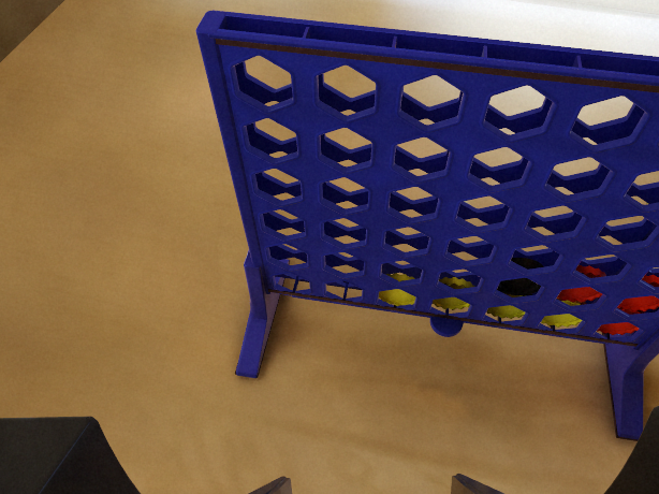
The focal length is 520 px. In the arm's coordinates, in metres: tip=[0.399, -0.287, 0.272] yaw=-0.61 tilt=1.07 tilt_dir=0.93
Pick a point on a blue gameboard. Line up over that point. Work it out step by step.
Blue gameboard: pixel (501, 72)
Where the gripper would land: below the image
Error right in the image ≈ 0.051 m
Error up in the image ≈ 0.132 m
Image right, in the arm's axes = (cos(yaw), sin(yaw)) = (cos(-0.61), sin(-0.61)) = (0.820, -0.573)
Image up, in the arm's axes = (-sin(yaw), cos(yaw)) = (0.573, 0.820)
Move = error right · image right + error up · image up = 0.051 · (0.820, -0.573) + 0.132 · (0.573, 0.820) = (0.117, 0.079) m
New position = tip + move = (0.399, -0.287) + (0.117, 0.079) = (0.516, -0.208) m
Distance to move = √(0.117² + 0.079²) = 0.141 m
Lined up before moving (within 0.02 m)? 0.141 ≥ 0.02, so no
